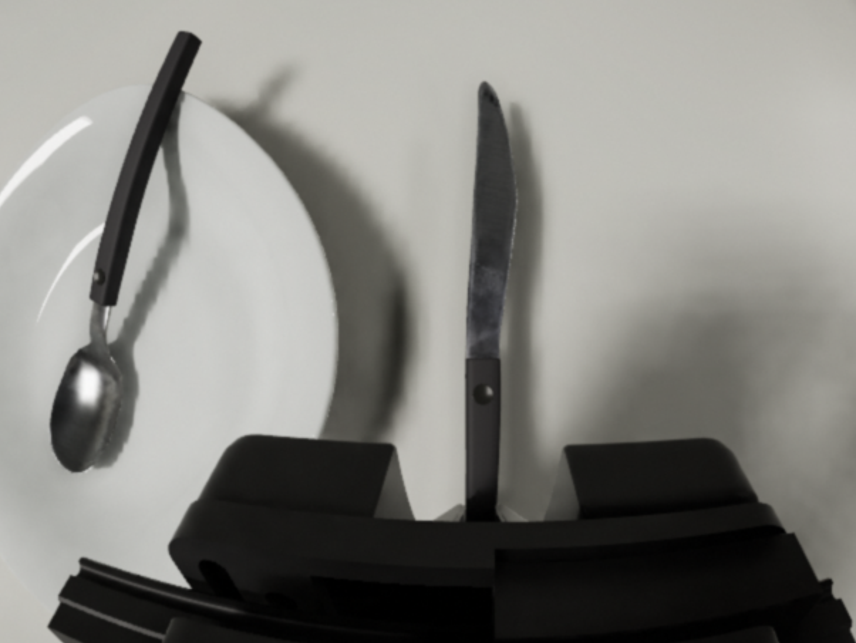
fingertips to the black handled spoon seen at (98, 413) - 16.9 cm
